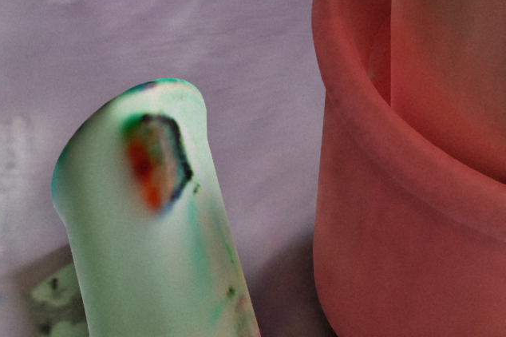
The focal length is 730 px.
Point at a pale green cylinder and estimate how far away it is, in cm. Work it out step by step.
Location: (138, 196)
Edge pixels: (69, 241), (224, 204)
Span in the image = sqrt((224 - 69)**2 + (241 - 204)**2) = 159 px
Physical span ~ 4.3 cm
Distance = focal length * physical span / span in the image = 730 * 4.3 / 159 = 19.7 cm
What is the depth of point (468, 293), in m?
0.149
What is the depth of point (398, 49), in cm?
14.7
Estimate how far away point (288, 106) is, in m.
0.277
